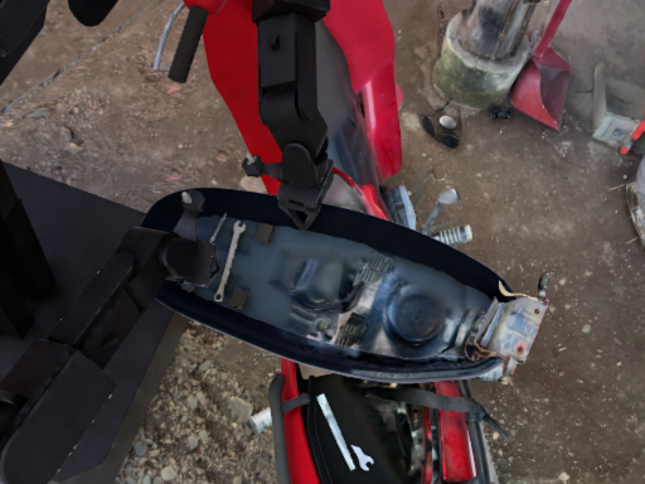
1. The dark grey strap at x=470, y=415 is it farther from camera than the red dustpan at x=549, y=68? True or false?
false
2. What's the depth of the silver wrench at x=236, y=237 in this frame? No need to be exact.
approximately 1.3 metres
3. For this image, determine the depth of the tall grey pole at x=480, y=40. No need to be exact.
approximately 2.1 metres
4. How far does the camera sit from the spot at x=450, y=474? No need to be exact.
approximately 1.1 metres
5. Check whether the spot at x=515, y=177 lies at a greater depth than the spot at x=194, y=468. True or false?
true
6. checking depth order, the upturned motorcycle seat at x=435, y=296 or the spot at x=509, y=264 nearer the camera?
the upturned motorcycle seat at x=435, y=296
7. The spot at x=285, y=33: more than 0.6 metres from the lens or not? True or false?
true
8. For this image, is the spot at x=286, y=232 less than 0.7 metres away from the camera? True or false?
false
